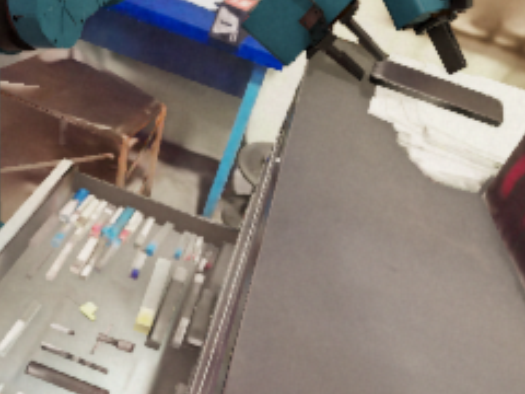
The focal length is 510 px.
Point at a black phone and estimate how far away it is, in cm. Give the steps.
Pixel: (401, 82)
Endpoints: (372, 68), (502, 115)
Apparent size = √((502 − 372)² + (115 − 68)²) = 138 px
Actual size ≈ 17.1 cm
Distance = focal length × actual size / apparent size = 510 × 17.1 / 138 = 63.2 cm
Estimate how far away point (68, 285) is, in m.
0.883
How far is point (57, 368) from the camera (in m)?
0.767
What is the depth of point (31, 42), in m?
0.425
